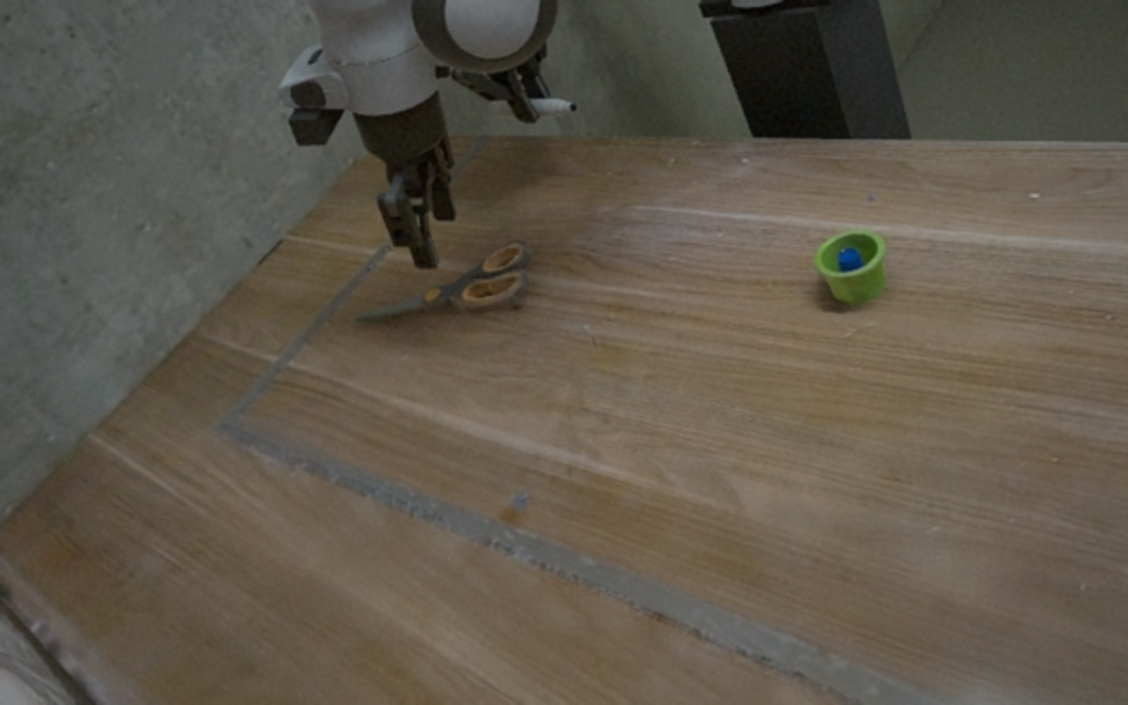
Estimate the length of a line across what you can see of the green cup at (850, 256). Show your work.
Real size ≈ 5.6 cm
Edges: (842, 232), (865, 301)
Size in the image = √((865 - 842)² + (301 - 232)²) = 73 px
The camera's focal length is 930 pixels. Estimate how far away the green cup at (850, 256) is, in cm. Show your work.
Distance from the camera = focal length × real size / size in the image = 930 × 5.6 / 73 = 71.3 cm
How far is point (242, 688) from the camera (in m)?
0.709
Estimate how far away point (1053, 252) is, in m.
0.655
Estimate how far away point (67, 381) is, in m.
1.076
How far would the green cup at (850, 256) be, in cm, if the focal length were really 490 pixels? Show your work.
Distance from the camera = focal length × real size / size in the image = 490 × 5.6 / 73 = 37.6 cm
